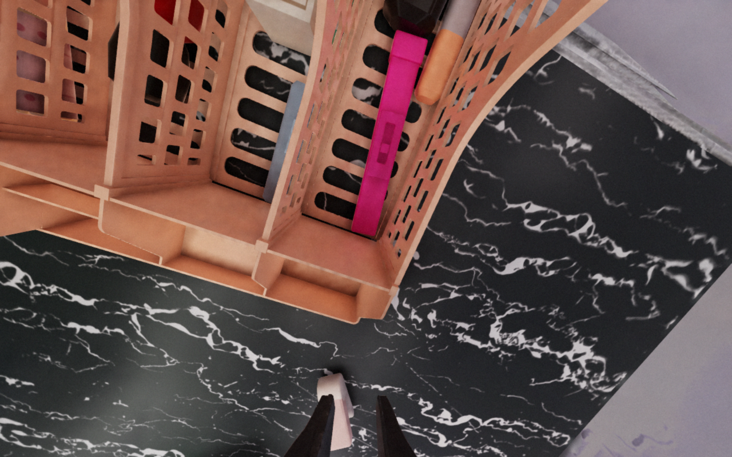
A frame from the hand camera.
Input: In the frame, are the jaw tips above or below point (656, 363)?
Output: below
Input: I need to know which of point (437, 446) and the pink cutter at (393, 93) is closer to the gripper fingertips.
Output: the pink cutter at (393, 93)
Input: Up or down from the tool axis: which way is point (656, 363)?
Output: down
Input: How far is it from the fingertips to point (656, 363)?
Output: 415 mm
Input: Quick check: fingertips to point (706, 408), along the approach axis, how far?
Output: 113 mm
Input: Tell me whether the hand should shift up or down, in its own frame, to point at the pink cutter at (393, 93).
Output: up
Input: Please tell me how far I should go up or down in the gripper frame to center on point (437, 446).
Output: down 178 mm
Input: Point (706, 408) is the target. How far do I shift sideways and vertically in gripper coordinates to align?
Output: right 376 mm / down 82 mm
